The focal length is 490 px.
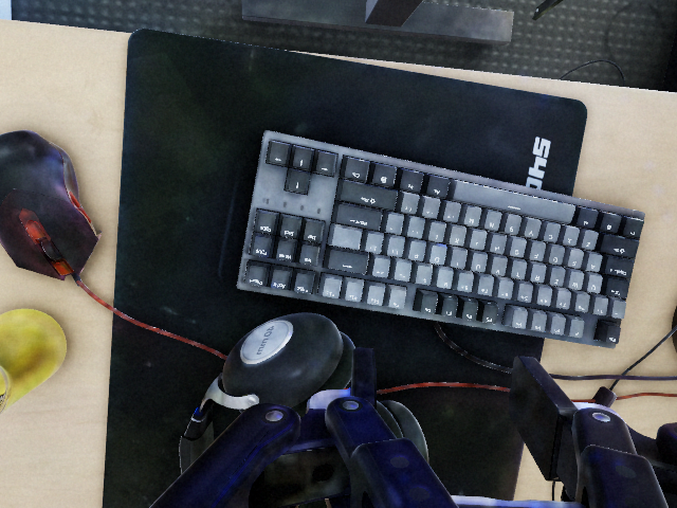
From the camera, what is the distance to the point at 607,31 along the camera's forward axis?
3.940ft

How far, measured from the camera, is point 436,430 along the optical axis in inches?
18.92

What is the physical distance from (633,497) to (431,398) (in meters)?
0.406

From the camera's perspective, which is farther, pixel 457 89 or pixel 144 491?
pixel 144 491

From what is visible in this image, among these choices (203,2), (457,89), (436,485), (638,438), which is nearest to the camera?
(436,485)

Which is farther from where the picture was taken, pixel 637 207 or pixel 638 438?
pixel 637 207

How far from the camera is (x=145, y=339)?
1.422ft

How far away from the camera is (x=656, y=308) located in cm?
49.0

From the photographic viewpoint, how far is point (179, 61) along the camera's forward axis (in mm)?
399

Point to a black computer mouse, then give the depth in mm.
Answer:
(20, 175), 369 mm

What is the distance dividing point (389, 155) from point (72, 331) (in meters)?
0.316

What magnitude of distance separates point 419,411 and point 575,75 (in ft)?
3.557

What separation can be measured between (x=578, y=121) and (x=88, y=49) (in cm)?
42.5

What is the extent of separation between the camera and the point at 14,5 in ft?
3.458

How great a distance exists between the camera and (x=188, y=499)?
8.7cm

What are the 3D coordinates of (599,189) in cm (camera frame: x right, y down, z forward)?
(25.1, -6.2, 46.2)

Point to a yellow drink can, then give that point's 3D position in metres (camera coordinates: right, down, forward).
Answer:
(5, 370), at (-0.236, 0.083, 0.353)

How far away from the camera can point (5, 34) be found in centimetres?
38.6

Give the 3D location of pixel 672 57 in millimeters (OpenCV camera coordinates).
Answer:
(840, -494, 1201)
